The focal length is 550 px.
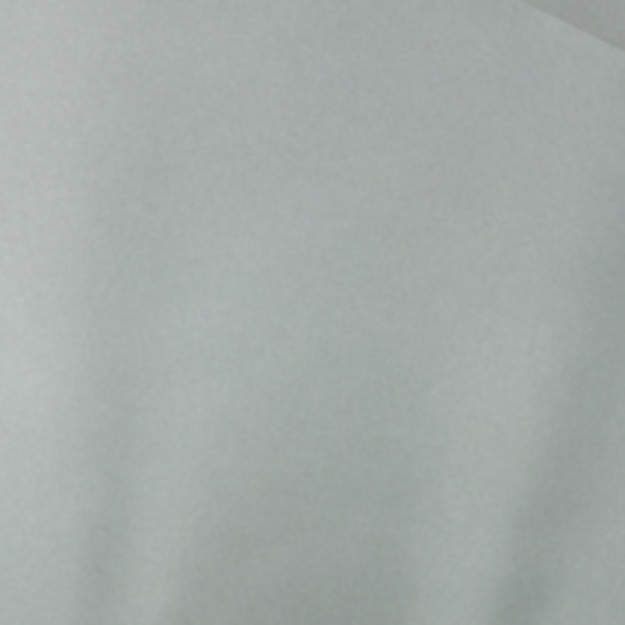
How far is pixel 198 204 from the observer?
6.16 inches

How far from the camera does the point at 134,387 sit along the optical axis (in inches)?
5.69

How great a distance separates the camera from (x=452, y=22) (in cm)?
17.2

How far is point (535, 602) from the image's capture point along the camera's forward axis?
0.141 meters

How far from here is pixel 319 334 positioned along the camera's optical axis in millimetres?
152

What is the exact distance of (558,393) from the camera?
154mm

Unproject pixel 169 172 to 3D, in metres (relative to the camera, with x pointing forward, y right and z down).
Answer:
(0.158, -0.040, -0.032)

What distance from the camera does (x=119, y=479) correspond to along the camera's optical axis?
139 mm

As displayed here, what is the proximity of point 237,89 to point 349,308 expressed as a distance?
0.208 ft

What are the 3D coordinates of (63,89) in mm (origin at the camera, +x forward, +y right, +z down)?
(160, -68, -52)

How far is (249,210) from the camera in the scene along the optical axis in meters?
0.157

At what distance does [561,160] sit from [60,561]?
17.2 centimetres

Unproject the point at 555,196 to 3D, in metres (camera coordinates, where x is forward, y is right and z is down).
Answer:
(0.165, 0.062, -0.024)

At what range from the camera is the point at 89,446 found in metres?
0.140
